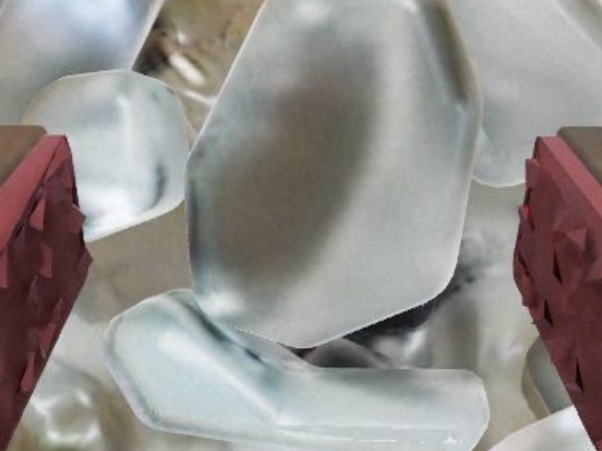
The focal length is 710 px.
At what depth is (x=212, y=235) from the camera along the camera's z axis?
0.269 feet

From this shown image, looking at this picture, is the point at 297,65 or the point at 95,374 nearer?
the point at 297,65

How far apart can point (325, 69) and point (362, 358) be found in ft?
0.167

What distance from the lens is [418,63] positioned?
7.4cm

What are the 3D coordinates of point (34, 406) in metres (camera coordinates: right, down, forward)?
(-0.052, 0.035, 0.139)

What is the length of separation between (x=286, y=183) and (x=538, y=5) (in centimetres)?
3.7

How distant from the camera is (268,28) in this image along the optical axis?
0.254ft

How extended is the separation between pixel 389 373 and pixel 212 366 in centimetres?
2.4

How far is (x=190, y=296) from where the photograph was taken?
0.098 m

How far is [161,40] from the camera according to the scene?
0.132 metres

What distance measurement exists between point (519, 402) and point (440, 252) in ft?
0.186

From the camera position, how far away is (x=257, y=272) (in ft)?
0.267

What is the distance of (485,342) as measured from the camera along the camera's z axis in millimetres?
123

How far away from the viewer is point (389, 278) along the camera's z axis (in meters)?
0.078

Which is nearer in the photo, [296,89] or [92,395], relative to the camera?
[296,89]

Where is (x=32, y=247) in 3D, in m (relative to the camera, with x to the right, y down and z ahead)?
(-0.023, 0.002, 0.061)

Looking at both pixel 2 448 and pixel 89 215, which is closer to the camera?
pixel 2 448

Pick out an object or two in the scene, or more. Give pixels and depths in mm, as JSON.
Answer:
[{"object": "clear grey chunk", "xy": [362, 196], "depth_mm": 77}]
